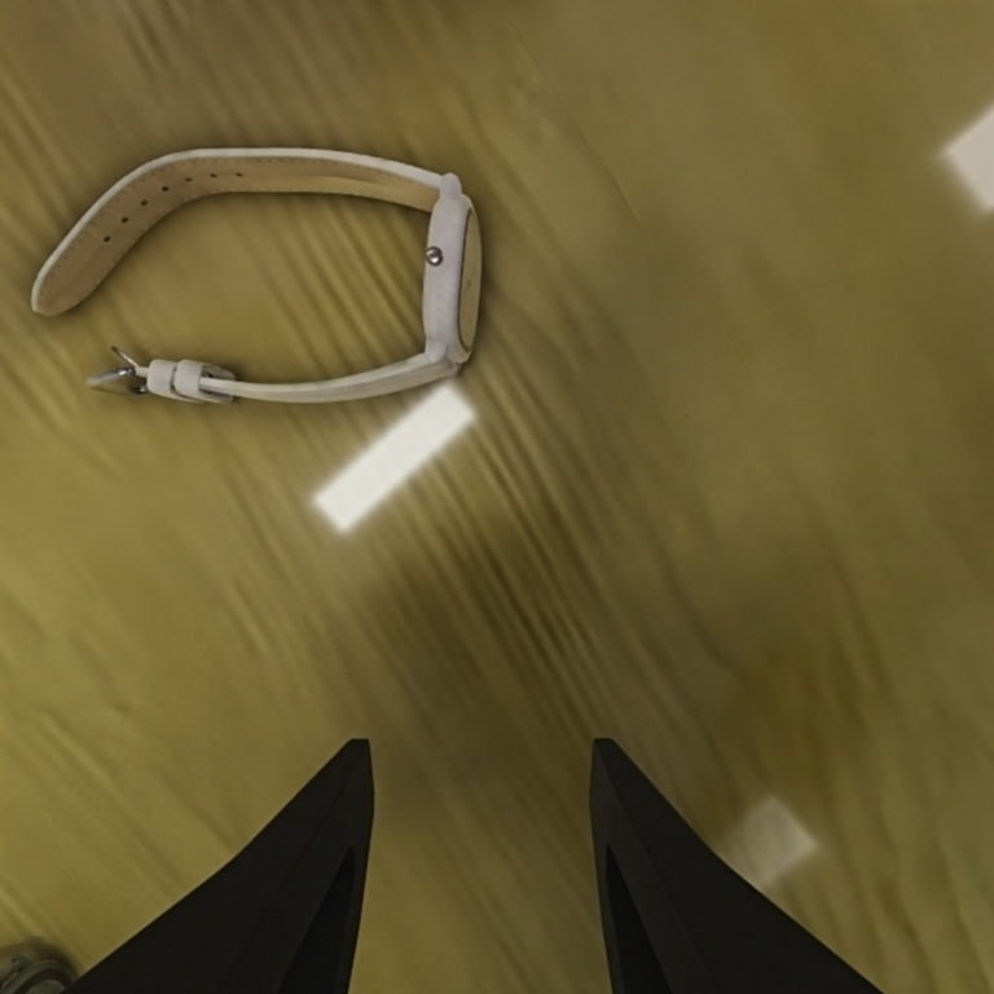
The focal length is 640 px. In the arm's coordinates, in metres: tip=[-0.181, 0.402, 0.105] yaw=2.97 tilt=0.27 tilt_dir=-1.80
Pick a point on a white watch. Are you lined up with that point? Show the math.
White watch: pixel (82, 269)
Spot straight below the gripper: (481, 631)
Gap right in the picture ~ -0.093 m
Gap up in the picture ~ 0.089 m
Picture right, in the arm's axes = (cos(yaw), sin(yaw)) = (cos(2.97), sin(2.97)) = (-0.985, 0.171)
Picture up, in the arm's axes = (-sin(yaw), cos(yaw)) = (-0.171, -0.985)
Move = gap right * picture right + gap up * picture up = -0.093 * (-0.985, 0.171) + 0.089 * (-0.171, -0.985) = (0.076, -0.104) m
Goal = tip + move = (-0.181, 0.402) + (0.076, -0.104) = (-0.105, 0.298) m
Length of the move = sqrt(0.076**2 + (-0.104)**2) = 0.129 m
Lined up (within 0.02 m)? 0.129 >= 0.02, so no
